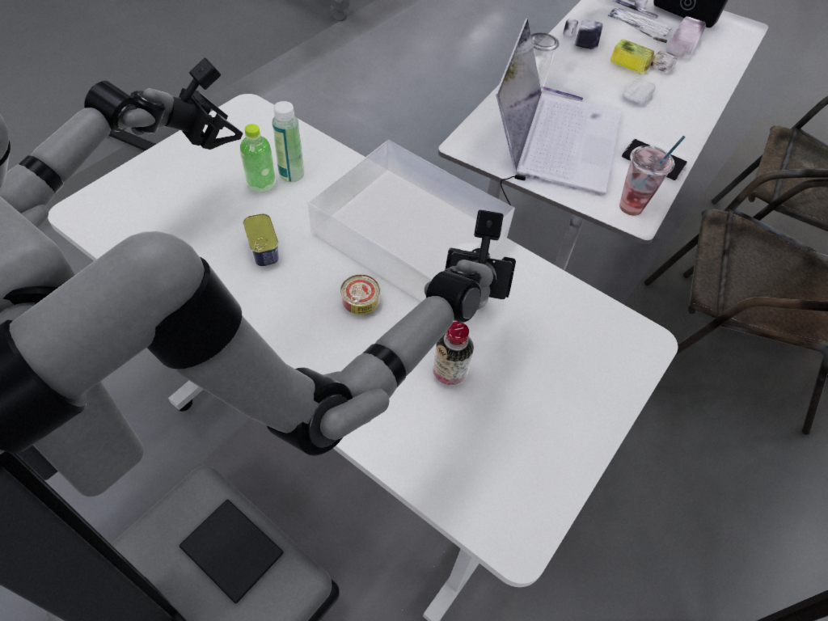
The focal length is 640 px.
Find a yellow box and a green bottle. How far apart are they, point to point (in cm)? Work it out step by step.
Yellow box: at (630, 56), depth ≈ 194.7 cm
Green bottle: at (255, 166), depth ≈ 134.1 cm
Offset in the image plane ≈ 109.8 cm
Depth offset = 194.7 - 134.1 = 60.6 cm
Total distance = sqrt(offset in the image plane^2 + depth offset^2) = sqrt(109.8^2 + 60.6^2) = 125.4 cm
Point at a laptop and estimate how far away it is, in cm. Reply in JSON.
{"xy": [551, 146], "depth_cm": 171.0}
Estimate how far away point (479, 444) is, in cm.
107.7
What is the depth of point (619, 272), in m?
2.39
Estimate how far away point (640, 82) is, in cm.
188.2
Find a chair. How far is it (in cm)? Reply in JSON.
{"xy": [738, 271], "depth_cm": 186.2}
